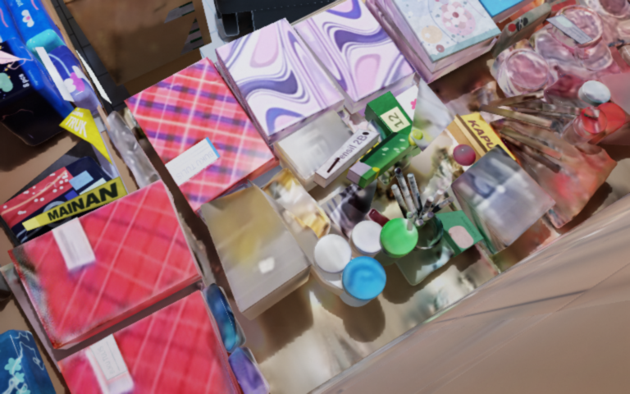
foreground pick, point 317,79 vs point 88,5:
Point 317,79
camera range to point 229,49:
37.7 inches
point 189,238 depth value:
37.0 inches
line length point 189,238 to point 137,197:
5.2 inches
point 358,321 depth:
35.7 inches
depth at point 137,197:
33.9 inches
